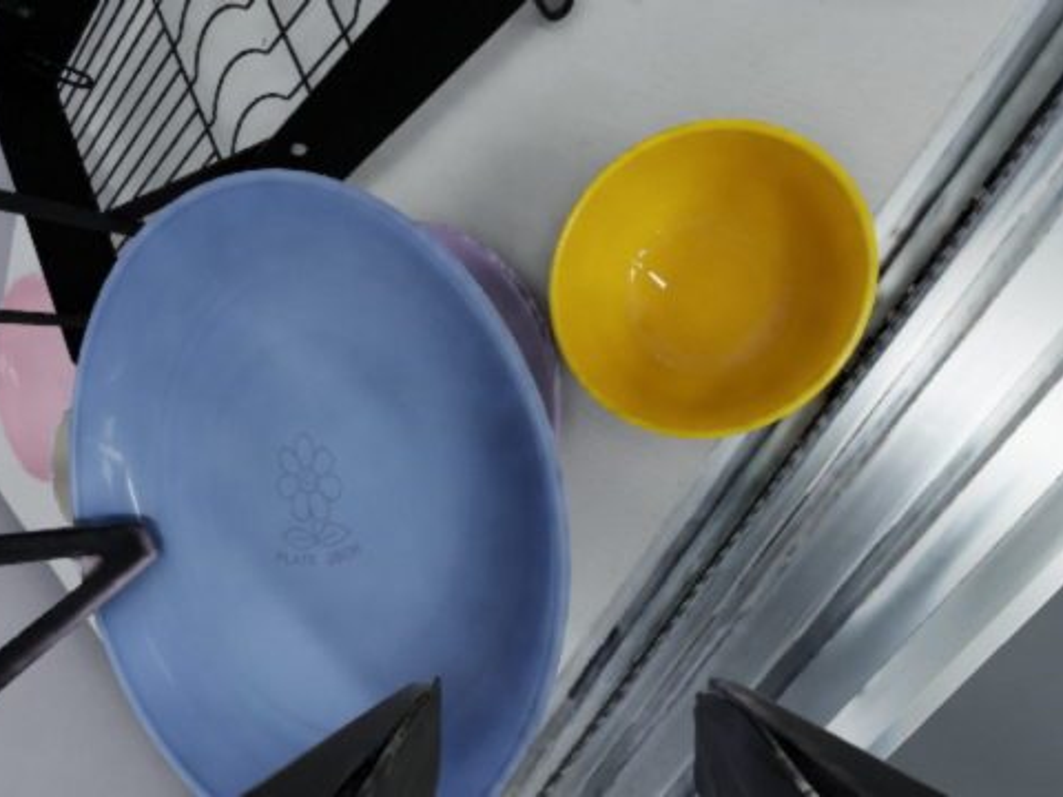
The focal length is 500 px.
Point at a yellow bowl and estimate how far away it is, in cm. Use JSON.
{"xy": [696, 335], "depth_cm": 22.8}
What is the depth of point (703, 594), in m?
0.23
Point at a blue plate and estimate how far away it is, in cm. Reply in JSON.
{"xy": [401, 470], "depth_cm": 15.3}
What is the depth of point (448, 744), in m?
0.14
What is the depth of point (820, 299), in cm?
19.2
